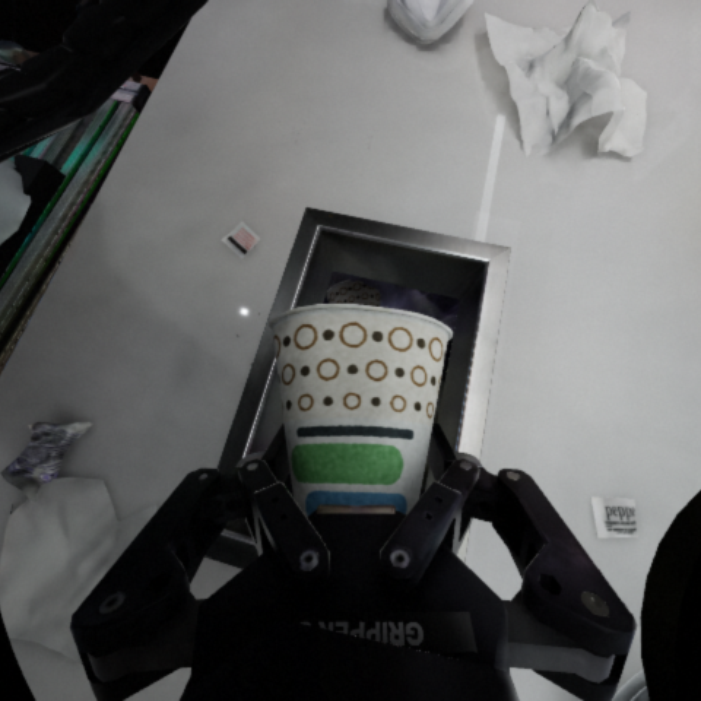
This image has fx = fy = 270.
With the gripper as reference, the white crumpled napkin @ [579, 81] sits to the right.
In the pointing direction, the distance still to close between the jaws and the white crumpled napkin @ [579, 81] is 13.6 centimetres.
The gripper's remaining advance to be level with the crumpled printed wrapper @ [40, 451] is 1.1 centimetres.
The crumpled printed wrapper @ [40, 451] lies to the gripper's left.
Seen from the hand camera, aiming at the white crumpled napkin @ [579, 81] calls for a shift up.
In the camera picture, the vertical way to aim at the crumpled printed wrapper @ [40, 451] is down.
